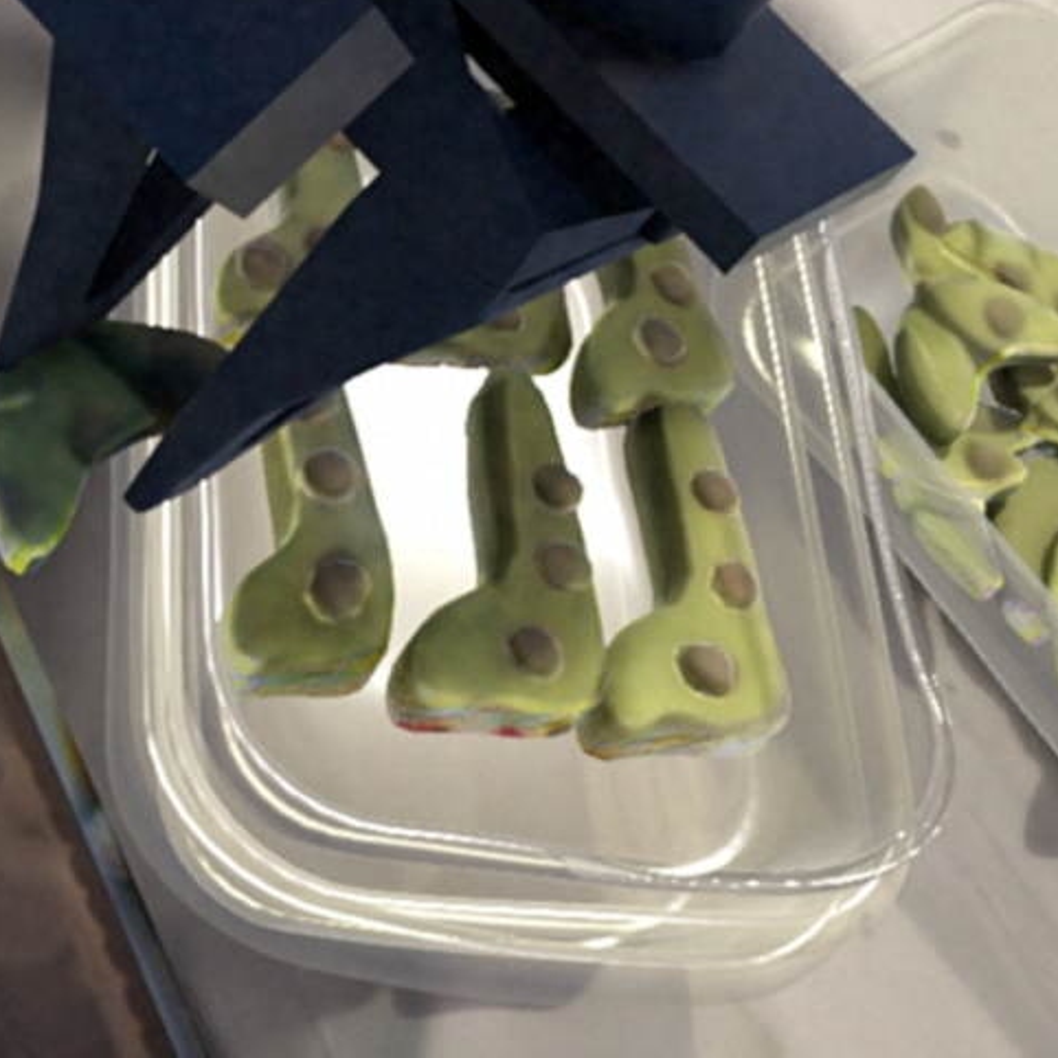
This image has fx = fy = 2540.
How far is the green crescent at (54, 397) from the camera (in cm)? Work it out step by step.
True size ≈ 1.8 cm
Opposite edges: (19, 365), (114, 454)
Apparent size = √((114 - 19)² + (454 - 365)²) = 130 px
Distance from the camera = focal length · true size / apparent size = 2540 · 1.8 / 130 = 35.2 cm
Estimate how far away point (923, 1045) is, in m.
0.444
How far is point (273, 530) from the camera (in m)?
0.412
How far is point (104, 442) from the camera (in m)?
0.344
